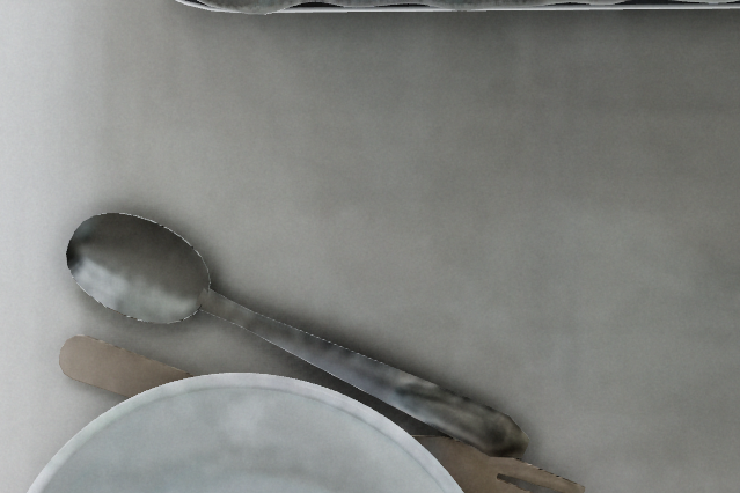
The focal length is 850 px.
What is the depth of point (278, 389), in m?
0.208
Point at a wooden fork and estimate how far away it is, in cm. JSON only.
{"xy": [480, 468], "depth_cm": 23.9}
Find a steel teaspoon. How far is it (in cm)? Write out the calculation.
Location: (163, 287)
Edge pixels: (71, 237), (526, 447)
Span in pixels = √((526 - 71)² + (447 - 237)²) = 501 px
Real span ≈ 14.6 cm
Depth = focal length · real span / span in pixels = 850 · 14.6 / 501 = 24.8 cm
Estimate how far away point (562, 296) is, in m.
0.239
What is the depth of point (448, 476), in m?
0.202
